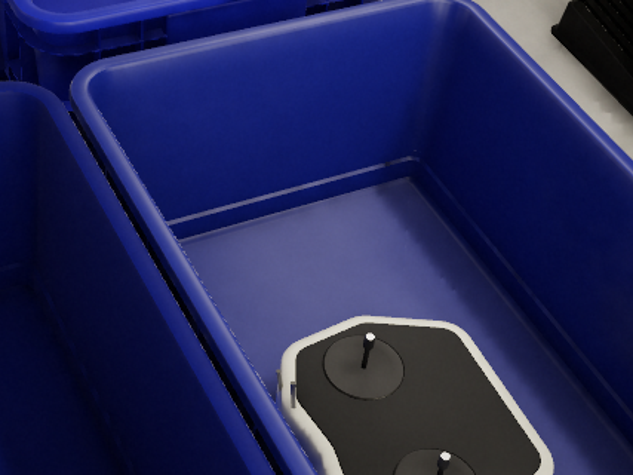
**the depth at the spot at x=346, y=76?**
About 0.882 m.

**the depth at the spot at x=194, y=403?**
About 0.622 m.

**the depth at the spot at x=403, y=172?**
About 0.971 m.

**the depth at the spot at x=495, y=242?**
About 0.902 m.

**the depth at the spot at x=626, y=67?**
About 1.055 m.

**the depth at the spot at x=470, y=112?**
About 0.895 m.

